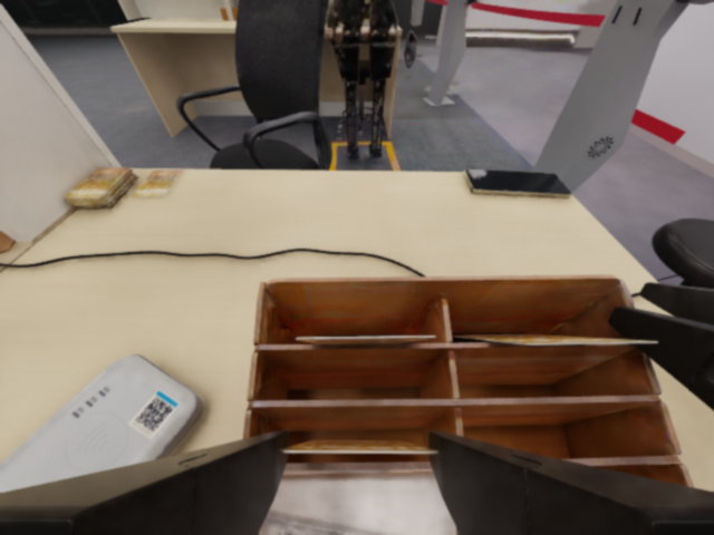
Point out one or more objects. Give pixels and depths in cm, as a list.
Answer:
- black smartphone (505, 186): 41.7 cm
- card (338, 451): 8.2 cm

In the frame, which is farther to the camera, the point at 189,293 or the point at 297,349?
the point at 189,293

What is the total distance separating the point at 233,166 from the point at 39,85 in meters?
0.69

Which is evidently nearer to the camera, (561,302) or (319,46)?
(561,302)

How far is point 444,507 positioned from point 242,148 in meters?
1.30

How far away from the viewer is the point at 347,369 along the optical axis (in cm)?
14.9

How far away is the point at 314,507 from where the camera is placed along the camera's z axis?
122mm

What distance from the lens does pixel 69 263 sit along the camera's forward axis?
312 mm

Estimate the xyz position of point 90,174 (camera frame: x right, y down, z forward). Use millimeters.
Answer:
(-434, -152, 406)

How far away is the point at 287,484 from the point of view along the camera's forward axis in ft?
0.42

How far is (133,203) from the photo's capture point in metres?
0.40

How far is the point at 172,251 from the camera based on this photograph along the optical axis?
0.33 meters

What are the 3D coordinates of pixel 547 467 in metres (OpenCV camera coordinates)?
(0.037, 0.038, 0.048)

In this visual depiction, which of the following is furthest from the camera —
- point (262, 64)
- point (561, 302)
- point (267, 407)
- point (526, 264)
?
point (262, 64)

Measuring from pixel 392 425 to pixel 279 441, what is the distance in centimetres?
10.2

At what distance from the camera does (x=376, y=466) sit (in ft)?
0.36

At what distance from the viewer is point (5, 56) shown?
0.31m

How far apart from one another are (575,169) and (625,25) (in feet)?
1.58
